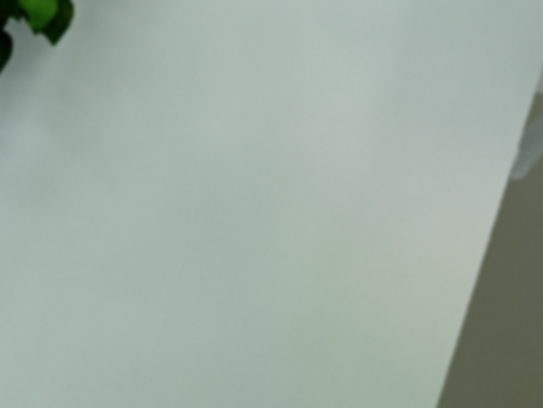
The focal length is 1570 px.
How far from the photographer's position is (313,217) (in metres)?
1.850

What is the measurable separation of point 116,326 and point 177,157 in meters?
0.214

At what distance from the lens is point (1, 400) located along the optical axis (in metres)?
1.746

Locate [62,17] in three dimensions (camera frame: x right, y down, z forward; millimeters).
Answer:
(-231, -205, 1728)

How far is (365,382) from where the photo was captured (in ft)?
5.899

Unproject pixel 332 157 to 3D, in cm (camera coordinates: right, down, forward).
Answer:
(7.2, -5.5, 187.5)

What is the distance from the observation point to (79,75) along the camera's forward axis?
1.871 metres

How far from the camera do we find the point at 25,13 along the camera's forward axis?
1.575 meters

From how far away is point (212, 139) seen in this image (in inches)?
73.44

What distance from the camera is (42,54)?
1.874 m

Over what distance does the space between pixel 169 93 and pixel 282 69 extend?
0.142 metres

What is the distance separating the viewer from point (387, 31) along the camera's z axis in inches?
76.10

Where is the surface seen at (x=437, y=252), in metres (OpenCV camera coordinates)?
(0.195, 0.057, 1.854)

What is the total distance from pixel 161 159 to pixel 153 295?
164 millimetres

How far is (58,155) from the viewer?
6.031ft
